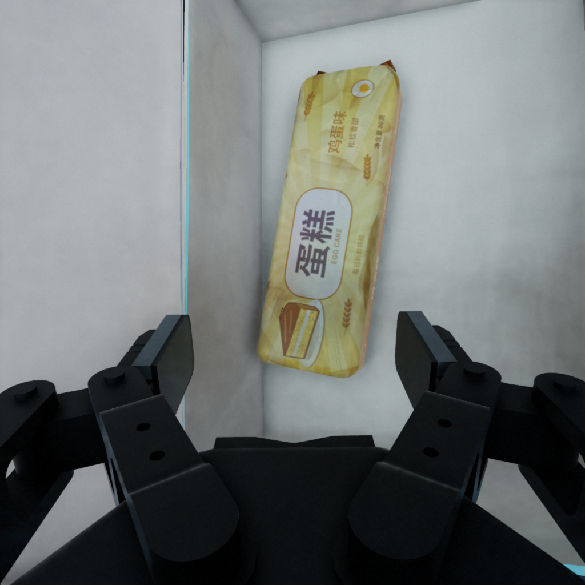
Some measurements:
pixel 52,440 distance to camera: 4.0 inches
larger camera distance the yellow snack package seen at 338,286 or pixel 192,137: the yellow snack package seen at 338,286
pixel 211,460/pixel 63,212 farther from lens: pixel 63,212
